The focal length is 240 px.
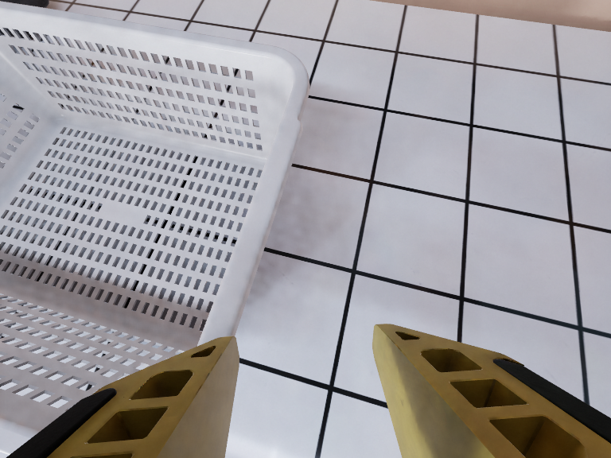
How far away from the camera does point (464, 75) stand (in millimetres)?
305

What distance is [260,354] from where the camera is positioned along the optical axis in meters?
0.21

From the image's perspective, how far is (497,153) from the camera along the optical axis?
0.879ft

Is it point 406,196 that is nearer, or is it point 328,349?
point 328,349

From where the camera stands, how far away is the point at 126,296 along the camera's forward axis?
223 millimetres

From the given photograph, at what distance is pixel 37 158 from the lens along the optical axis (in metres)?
0.28

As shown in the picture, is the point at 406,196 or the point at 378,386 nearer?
the point at 378,386

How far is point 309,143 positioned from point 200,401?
0.868 feet

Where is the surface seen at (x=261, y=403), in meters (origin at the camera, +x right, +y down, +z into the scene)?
(-0.036, 0.144, 0.199)

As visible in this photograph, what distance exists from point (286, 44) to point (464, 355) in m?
0.40

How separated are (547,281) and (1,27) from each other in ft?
1.79

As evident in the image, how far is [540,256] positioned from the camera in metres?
0.23

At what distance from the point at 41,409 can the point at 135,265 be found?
0.451 ft

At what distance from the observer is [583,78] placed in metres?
0.30

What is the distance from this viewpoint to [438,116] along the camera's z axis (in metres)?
0.29

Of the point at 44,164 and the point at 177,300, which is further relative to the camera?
the point at 44,164

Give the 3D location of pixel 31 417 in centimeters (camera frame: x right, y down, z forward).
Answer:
(-12.8, 8.8, 11.3)
